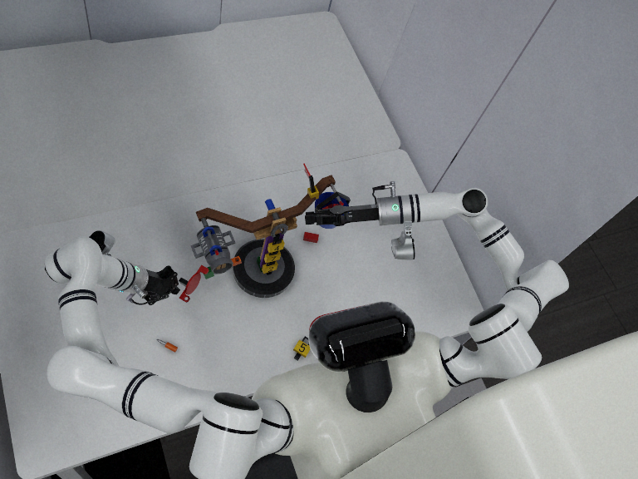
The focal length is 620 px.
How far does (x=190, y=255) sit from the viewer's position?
159.1 centimetres

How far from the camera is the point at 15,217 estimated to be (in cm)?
155.0

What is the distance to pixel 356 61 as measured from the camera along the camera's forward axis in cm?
203.9

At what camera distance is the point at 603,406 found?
1.604ft

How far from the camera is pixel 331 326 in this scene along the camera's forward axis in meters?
0.920

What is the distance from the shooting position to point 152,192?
1.659m

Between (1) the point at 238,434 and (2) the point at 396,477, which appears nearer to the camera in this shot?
(2) the point at 396,477

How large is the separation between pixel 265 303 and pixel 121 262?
48.8 cm

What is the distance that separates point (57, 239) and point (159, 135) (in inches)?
16.22

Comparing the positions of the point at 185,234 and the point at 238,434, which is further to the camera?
the point at 185,234

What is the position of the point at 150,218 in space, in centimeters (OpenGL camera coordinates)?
(-44.3, 5.6, -162.0)

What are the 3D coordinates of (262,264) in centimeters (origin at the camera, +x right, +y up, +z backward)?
(-13.9, -6.3, -152.9)

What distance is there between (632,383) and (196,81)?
1616 mm

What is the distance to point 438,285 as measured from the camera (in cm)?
168.9

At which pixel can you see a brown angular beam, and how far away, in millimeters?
(323, 186), 1408 millimeters

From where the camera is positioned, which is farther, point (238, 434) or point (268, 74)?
point (268, 74)

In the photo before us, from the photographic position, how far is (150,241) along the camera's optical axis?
5.211 feet

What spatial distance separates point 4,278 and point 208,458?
2.973 ft

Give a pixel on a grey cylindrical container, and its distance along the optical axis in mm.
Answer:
(218,240), 1378 mm
